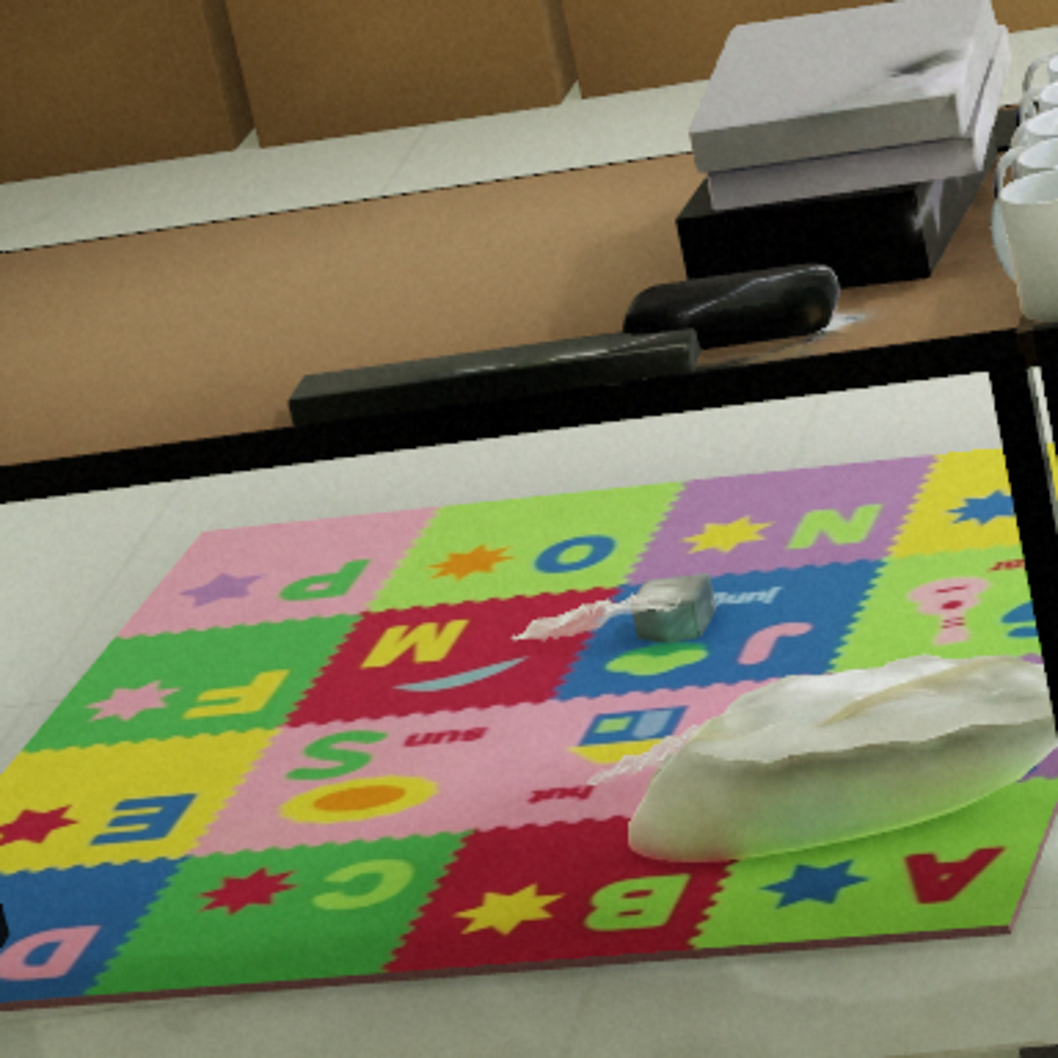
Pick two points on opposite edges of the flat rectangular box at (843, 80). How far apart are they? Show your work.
True span ≈ 24.0 cm
Edge pixels: (700, 101), (989, 59)
Apparent span = sqrt((989 - 700)^2 + (101 - 59)^2) = 292 px
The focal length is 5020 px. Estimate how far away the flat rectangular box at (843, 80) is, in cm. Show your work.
Distance = focal length * true span / apparent span = 5020 * 24.0 / 292 = 412.6 cm
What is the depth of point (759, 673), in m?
5.152
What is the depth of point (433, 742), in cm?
515.3
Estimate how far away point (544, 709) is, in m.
5.178
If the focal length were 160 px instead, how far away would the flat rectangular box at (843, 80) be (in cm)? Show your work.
Distance = focal length * true span / apparent span = 160 * 24.0 / 292 = 13.2 cm
